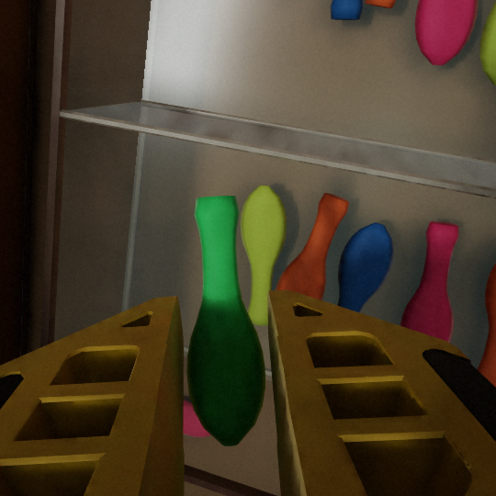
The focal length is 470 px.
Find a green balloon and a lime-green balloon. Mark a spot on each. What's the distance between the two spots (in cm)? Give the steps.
Green balloon: at (210, 362), depth ≈ 8.9 cm
Lime-green balloon: at (259, 213), depth ≈ 14.9 cm
Gap across the image ≈ 2.8 cm
Depth gap = 14.9 − 8.9 = 6.0 cm
Distance = √(gap across the image² + depth gap²) = √(2.8² + 6.0²) = 6.6 cm
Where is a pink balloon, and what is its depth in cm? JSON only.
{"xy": [421, 309], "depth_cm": 14.3}
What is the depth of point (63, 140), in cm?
11.5
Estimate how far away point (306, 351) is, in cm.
6.8
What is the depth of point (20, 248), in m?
0.185
